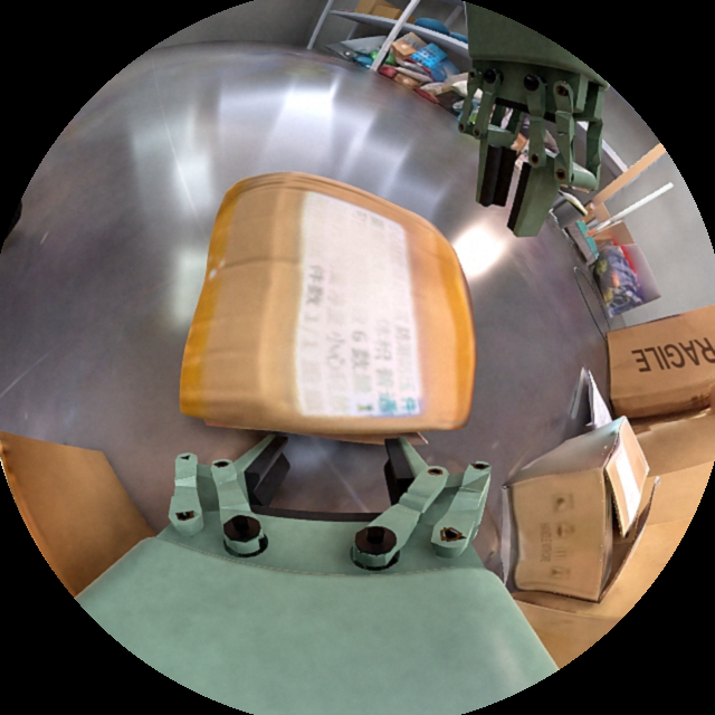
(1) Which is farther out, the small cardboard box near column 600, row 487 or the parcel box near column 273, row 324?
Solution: small cardboard box
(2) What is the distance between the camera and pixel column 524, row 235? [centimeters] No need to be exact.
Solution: 13
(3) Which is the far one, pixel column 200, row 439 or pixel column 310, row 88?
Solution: pixel column 310, row 88
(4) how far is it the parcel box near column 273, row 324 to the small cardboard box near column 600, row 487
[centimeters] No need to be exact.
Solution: 30
